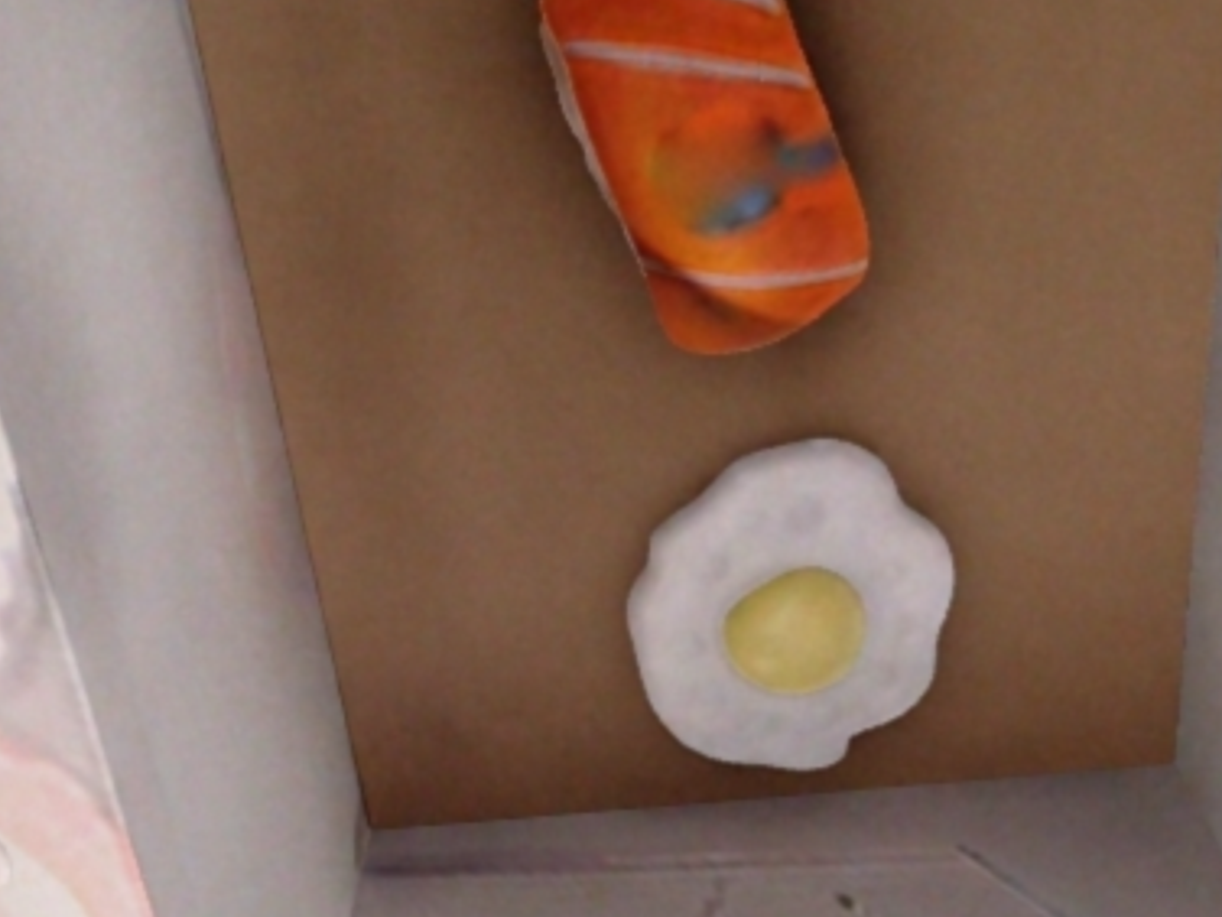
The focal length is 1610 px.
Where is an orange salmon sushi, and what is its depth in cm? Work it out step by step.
Location: (706, 235)
Endpoints: (599, 188), (822, 103)
Span in pixels = sqrt((822 - 599)**2 + (188 - 103)**2) = 239 px
Actual span ~ 3.3 cm
Distance = focal length * actual span / span in pixels = 1610 * 3.3 / 239 = 22.2 cm
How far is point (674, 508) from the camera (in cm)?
26.5
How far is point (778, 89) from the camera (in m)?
0.211
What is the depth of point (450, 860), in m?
0.290
